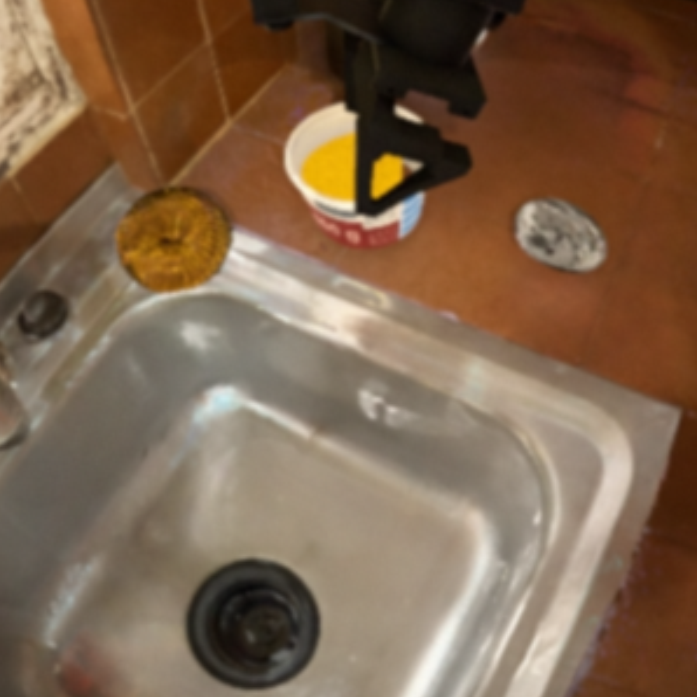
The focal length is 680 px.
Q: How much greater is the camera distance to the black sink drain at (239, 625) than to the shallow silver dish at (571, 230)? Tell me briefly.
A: 84 millimeters farther.
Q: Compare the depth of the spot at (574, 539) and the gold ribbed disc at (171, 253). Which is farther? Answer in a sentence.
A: The gold ribbed disc at (171, 253) sits farther back.
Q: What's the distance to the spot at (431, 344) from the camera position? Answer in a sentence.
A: I'd say 488 millimeters.
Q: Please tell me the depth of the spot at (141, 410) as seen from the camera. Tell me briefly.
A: Looks like 593 millimeters.
